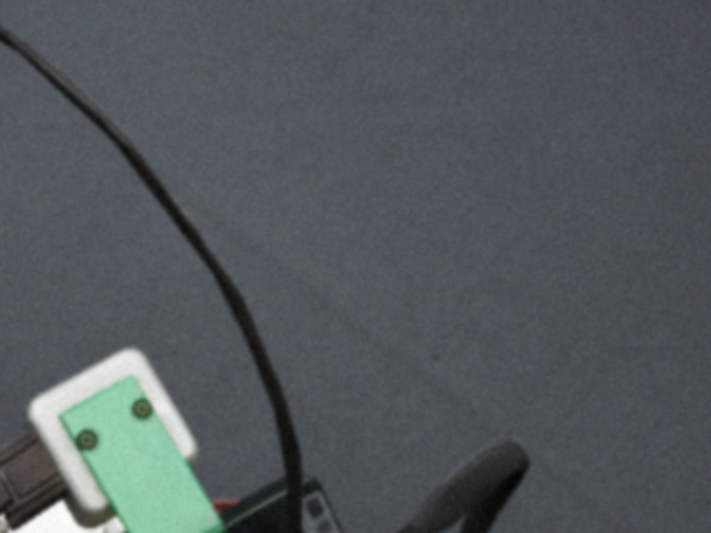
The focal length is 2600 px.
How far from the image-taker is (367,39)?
1026 millimetres

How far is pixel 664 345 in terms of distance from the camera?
99.3cm

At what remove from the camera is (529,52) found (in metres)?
1.033

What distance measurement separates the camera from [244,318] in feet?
2.160

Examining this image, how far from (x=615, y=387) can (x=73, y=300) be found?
0.207 m

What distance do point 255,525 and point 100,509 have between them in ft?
0.189

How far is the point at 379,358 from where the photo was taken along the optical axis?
3.204 feet

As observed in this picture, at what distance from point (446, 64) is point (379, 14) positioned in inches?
1.32

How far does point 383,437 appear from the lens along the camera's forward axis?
0.965 m

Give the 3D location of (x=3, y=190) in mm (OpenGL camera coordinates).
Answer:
(-134, 29, -983)

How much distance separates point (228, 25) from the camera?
3.347ft

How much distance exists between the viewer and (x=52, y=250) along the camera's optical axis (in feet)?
3.202

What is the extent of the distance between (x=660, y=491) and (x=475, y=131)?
159 millimetres

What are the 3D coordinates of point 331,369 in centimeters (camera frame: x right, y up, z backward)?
(-0.9, -3.9, -97.3)

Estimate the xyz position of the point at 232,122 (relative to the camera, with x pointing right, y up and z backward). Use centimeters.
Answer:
(-4.7, 5.6, -100.5)

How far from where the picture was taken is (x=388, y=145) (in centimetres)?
101.0

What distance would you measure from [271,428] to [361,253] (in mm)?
79
